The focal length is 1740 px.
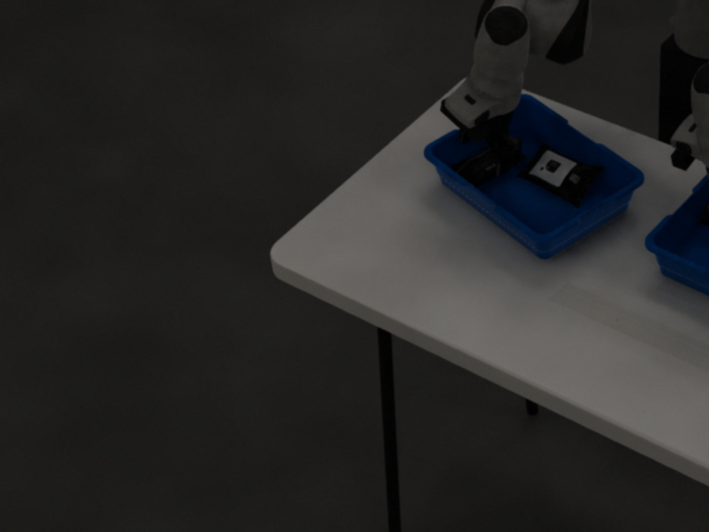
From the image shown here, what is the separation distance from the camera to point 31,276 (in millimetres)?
4204

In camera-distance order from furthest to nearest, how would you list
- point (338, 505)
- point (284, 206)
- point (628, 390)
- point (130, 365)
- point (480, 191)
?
point (284, 206) → point (130, 365) → point (338, 505) → point (480, 191) → point (628, 390)

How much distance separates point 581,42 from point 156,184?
1.823m

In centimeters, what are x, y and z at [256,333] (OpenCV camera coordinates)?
(-22.5, 15.4, 399.7)

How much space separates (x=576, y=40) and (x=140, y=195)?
181.9cm

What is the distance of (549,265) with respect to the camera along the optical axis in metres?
2.893

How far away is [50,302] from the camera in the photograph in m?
4.128

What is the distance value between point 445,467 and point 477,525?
6.67 inches

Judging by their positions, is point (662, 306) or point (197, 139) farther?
point (197, 139)

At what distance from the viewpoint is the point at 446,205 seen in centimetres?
302.7

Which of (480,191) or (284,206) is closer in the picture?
(480,191)

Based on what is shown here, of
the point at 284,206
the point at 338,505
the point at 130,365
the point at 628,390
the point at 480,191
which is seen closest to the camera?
the point at 628,390

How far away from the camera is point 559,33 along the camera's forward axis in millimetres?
2827

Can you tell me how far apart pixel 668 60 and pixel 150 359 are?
138.2cm

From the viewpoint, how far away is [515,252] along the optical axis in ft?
9.593

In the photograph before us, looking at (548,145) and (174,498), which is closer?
(548,145)

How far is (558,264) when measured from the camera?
9.491ft

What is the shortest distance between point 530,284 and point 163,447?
1.190m

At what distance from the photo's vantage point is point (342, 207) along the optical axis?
10.011 ft

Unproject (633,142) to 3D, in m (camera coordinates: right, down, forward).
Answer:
(0.497, -0.219, 3.098)

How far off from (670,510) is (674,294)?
33.28 inches

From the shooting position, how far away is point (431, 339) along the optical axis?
2804 millimetres

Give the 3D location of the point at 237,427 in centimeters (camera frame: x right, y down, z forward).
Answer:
(-25.3, 35.0, 378.4)
